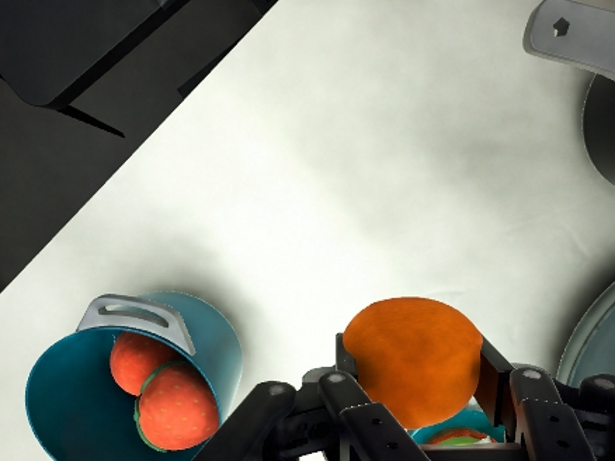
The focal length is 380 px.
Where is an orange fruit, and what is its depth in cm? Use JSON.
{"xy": [414, 339], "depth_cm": 13.5}
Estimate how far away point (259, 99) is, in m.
0.253
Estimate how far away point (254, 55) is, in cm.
24.6
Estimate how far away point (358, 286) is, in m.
0.287
